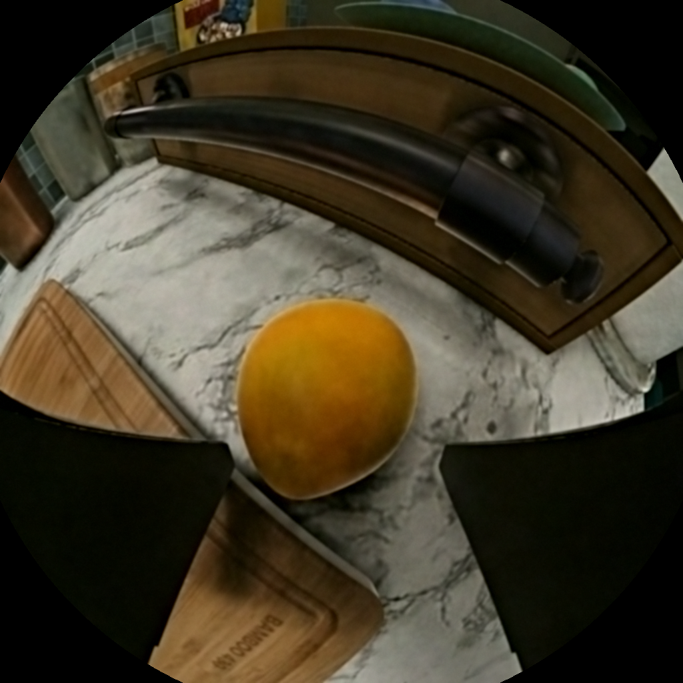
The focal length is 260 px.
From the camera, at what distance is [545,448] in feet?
0.108

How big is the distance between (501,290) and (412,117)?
0.319 ft

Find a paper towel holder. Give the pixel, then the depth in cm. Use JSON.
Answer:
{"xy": [624, 363], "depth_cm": 11.8}

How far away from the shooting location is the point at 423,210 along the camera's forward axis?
0.061m

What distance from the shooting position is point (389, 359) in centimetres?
6.9

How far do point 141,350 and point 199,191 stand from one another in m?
0.138

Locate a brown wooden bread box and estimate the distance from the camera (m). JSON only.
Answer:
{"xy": [344, 108], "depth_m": 0.052}

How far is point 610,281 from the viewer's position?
0.230 feet

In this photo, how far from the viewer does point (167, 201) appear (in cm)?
15.9

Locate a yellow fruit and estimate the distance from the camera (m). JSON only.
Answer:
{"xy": [327, 375], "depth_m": 0.061}

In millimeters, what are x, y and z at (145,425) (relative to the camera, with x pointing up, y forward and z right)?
(-33, 79, -78)

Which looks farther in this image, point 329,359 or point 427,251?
point 427,251

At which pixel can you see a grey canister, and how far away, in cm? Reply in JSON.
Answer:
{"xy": [110, 160], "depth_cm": 17.3}

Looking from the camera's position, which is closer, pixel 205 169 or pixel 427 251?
pixel 427 251

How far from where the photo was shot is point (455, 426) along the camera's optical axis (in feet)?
0.360

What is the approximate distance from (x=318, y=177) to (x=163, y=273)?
0.110 m

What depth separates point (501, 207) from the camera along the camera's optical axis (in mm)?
45

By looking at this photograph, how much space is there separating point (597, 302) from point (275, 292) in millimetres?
169

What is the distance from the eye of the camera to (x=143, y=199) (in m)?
0.161

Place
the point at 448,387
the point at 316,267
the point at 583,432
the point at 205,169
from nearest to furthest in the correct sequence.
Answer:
1. the point at 583,432
2. the point at 448,387
3. the point at 316,267
4. the point at 205,169

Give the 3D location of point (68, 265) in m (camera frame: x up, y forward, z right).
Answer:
(0.067, 0.129, -0.240)
